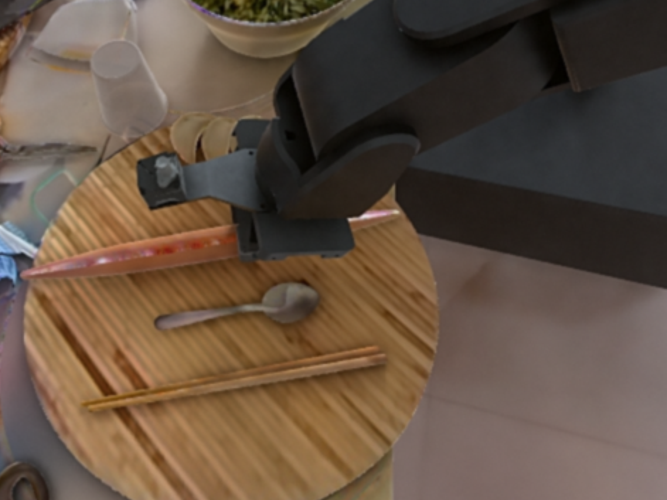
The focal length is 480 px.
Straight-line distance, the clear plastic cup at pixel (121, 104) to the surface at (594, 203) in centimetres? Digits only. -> 65.7
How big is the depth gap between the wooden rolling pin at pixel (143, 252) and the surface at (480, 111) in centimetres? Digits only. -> 11.1
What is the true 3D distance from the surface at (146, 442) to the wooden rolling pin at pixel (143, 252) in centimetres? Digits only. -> 14.5
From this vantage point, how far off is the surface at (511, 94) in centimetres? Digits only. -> 24.5
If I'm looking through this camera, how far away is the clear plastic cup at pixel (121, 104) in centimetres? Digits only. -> 41.9
